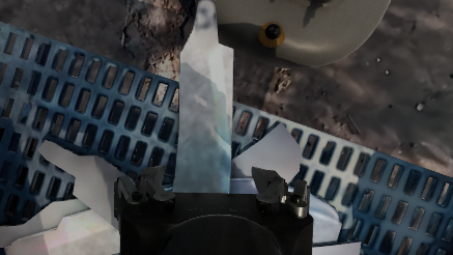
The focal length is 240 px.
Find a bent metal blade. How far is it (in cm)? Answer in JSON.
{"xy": [210, 162], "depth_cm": 25.3}
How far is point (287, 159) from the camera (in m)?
0.26
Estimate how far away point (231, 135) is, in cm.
25.5
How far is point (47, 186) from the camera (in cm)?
27.1
